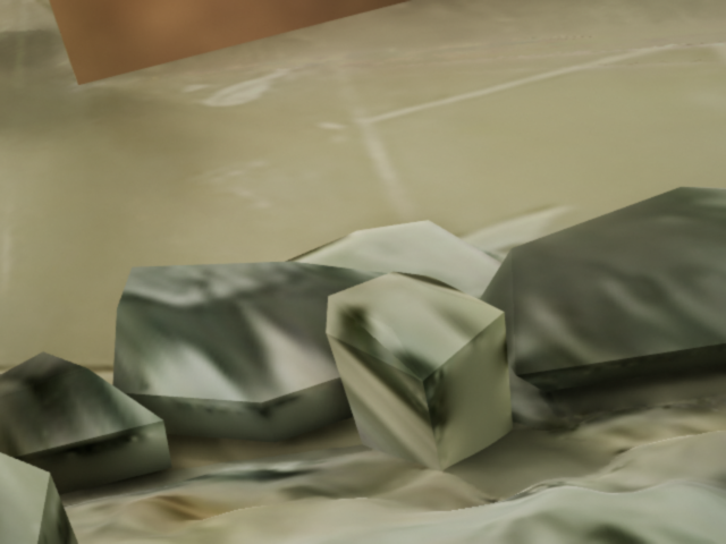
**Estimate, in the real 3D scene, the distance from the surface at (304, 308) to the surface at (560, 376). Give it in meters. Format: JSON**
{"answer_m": 0.104}

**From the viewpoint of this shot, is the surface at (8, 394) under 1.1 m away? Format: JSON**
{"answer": true}

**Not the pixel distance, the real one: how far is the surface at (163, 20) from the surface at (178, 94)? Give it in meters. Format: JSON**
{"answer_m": 0.060}

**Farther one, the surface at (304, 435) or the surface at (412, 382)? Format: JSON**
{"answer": "surface at (304, 435)"}

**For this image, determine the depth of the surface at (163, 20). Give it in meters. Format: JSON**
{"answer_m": 0.797}

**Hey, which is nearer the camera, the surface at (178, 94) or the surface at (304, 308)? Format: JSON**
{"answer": "surface at (304, 308)"}

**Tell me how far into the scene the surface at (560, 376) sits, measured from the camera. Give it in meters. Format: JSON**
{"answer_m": 0.475}

